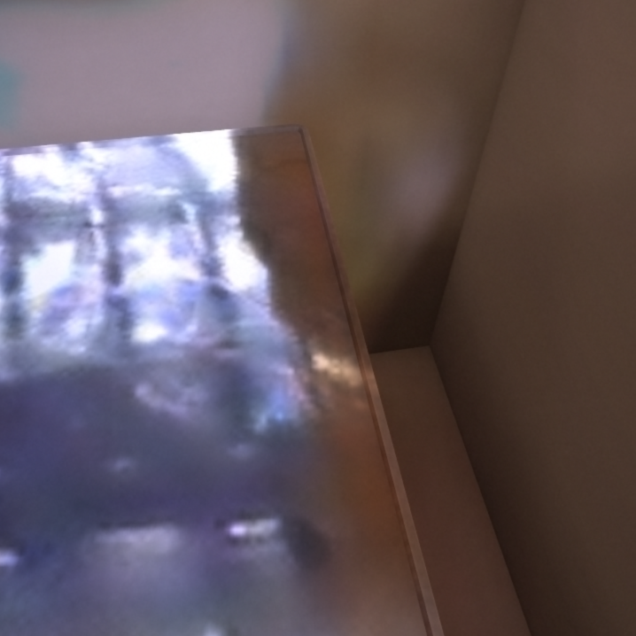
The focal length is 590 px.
### Taking the spot at pixel [103, 621] as the closer one, how much farther is the spot at pixel [461, 414]? Roughly is fine.
47 cm

### Determine whether the spot at pixel [494, 60] is positioned farther from the camera than the spot at pixel [502, 556]. Reply YES or NO.
NO

### How far does the spot at pixel [185, 112] lie from the point of view of this shot? Roughly is fine.
49 cm

### What's the z-distance of the spot at pixel [47, 199] from the camera? Roughly is fine.
44 cm

### How far away from the viewer does the spot at pixel [501, 465] sit? Roughly is fine.
63 cm

